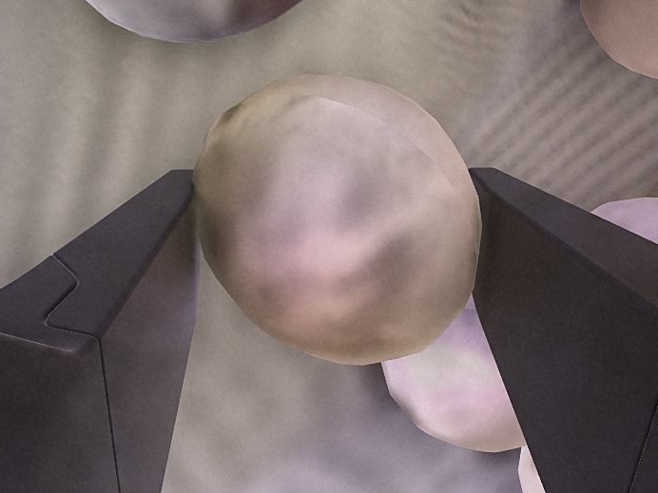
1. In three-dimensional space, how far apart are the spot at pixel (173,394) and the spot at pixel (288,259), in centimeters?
2.2 centimeters
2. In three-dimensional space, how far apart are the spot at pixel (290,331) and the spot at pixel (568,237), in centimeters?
3.6 centimeters
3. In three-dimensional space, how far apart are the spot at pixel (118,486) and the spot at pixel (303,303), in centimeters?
3.3 centimeters
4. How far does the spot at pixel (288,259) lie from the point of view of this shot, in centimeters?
9.3 centimeters
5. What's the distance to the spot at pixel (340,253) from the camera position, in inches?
3.6 inches
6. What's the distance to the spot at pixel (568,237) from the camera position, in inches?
3.4 inches
